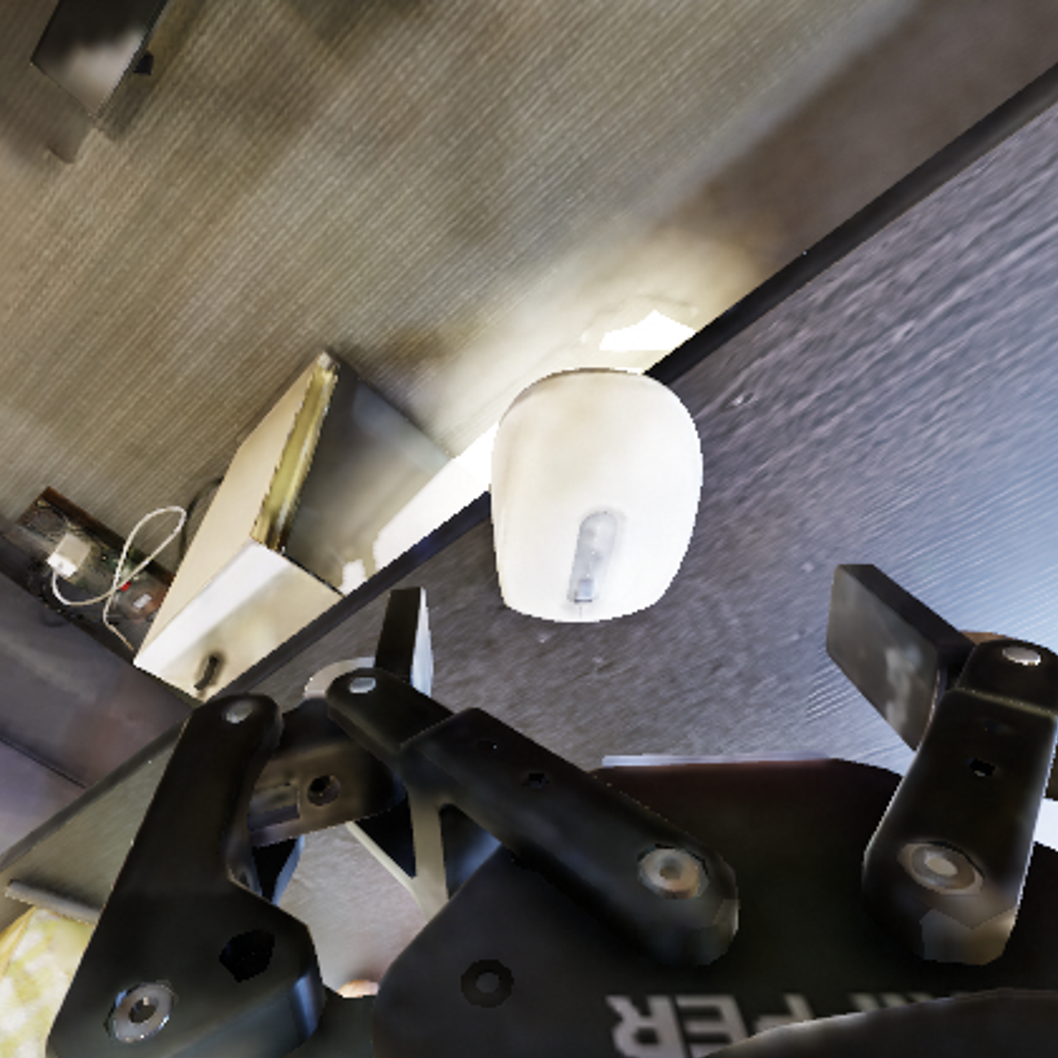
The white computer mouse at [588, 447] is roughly 0.060 metres across.
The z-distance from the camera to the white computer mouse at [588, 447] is 0.194 metres.
